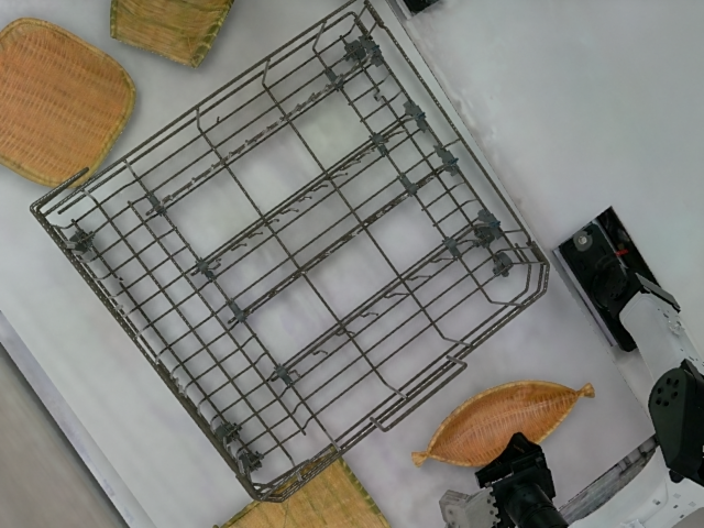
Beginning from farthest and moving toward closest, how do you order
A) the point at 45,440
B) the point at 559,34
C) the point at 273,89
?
the point at 559,34
the point at 273,89
the point at 45,440

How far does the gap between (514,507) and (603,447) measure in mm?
252

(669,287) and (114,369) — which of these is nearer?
(114,369)

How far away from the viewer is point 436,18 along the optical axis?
1207 mm

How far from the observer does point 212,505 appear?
1.15 metres

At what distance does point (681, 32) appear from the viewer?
1.28 metres

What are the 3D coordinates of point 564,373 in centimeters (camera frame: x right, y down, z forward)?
(32.9, 16.9, 124.2)

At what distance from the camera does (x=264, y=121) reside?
3.816ft

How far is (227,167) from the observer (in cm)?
111.3

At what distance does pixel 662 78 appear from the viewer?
1.27 metres

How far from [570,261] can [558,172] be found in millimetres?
139

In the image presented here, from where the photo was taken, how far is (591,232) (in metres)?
1.24

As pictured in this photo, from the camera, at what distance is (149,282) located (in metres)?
1.13

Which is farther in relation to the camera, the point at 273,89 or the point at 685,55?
the point at 685,55

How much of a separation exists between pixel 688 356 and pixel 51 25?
3.017ft

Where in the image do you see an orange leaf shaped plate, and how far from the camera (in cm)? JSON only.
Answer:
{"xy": [451, 441], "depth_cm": 118.8}

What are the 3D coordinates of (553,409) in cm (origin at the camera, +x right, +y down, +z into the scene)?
(30.4, 21.9, 120.9)

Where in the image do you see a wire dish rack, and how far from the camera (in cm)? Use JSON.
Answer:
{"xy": [81, 245], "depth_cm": 108.4}

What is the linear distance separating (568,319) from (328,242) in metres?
0.39
